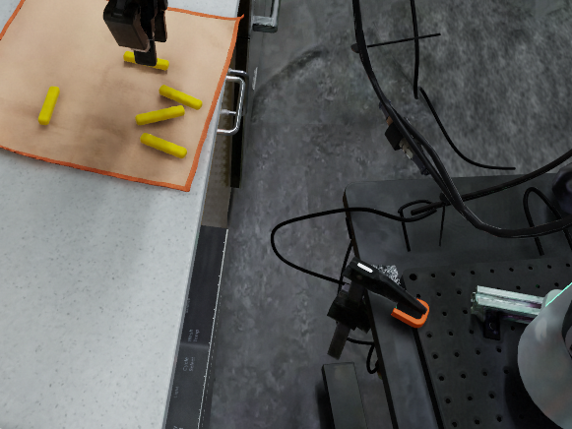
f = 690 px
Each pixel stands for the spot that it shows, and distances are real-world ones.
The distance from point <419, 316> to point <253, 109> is 1299 mm.
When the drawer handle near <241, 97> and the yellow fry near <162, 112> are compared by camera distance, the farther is the drawer handle.
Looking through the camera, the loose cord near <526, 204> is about 865 mm away.
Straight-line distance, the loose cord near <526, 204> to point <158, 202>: 461 mm.
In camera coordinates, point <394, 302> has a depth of 821 mm.
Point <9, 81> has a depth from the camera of 782 mm.
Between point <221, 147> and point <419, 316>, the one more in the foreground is point <419, 316>.
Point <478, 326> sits 796 mm from the camera.
